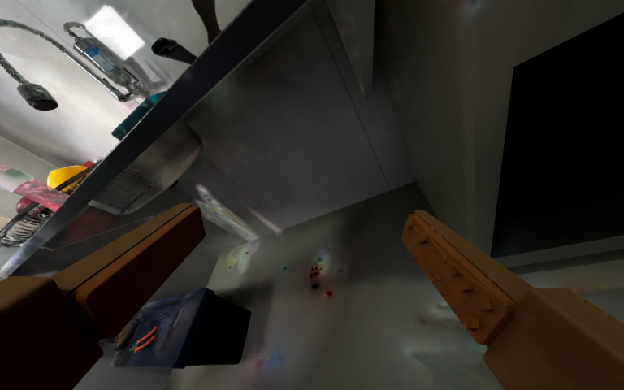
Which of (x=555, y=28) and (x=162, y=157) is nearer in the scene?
(x=555, y=28)

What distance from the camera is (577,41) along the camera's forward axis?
18.0 centimetres

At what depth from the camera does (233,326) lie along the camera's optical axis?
0.914m

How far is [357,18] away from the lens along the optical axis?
0.226 metres

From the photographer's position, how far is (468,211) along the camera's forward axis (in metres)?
0.377

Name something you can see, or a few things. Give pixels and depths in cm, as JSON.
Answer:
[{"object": "black round dish rack", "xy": [20, 217], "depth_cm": 62.3}, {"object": "frying pan", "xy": [177, 49], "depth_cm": 31.7}, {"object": "chrome faucet", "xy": [121, 76], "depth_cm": 63.0}, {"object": "yellow bowl", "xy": [66, 175], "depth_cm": 70.5}]

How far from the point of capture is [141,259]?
0.135 feet

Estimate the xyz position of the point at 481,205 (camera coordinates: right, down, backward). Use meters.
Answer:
(0.334, 0.022, -0.358)

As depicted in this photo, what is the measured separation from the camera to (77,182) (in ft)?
2.361

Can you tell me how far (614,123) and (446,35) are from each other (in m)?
0.258

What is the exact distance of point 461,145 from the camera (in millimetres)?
282

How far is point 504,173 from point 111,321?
44.2 centimetres

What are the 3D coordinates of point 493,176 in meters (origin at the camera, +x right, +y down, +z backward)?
(0.307, -0.031, -0.307)

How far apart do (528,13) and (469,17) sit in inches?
2.09

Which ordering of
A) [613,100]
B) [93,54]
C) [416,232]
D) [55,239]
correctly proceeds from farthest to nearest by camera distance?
[55,239], [93,54], [613,100], [416,232]

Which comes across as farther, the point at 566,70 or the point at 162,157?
the point at 162,157

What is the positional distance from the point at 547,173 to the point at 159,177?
33.19 inches

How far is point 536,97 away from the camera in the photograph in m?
0.216
